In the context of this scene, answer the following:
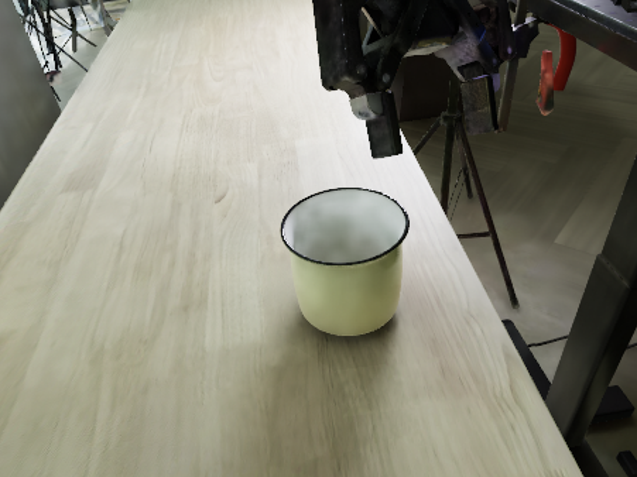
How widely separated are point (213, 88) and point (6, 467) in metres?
0.659

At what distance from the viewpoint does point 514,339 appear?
3.976ft

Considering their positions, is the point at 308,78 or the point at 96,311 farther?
the point at 308,78

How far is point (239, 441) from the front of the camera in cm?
34.0

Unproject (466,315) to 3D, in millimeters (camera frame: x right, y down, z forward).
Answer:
(119, 63, 415)

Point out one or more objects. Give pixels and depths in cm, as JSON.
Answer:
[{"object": "yellow enamel cup", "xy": [358, 288], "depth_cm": 36.6}, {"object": "light stand", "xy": [451, 119], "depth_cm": 126.7}]

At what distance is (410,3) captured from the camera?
0.303m

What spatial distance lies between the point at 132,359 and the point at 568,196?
1617 millimetres

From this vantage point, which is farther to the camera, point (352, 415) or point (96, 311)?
point (96, 311)

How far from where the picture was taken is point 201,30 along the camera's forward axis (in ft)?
3.655

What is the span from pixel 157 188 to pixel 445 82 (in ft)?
5.724

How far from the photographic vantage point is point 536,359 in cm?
120.4

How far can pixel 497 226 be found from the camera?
160.2cm

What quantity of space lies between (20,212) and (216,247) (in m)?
0.278

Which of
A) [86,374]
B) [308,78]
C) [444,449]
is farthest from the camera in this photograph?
[308,78]

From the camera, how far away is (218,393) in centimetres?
37.3

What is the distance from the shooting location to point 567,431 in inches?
37.70

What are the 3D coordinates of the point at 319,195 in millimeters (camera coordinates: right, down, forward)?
(0, -35, 417)
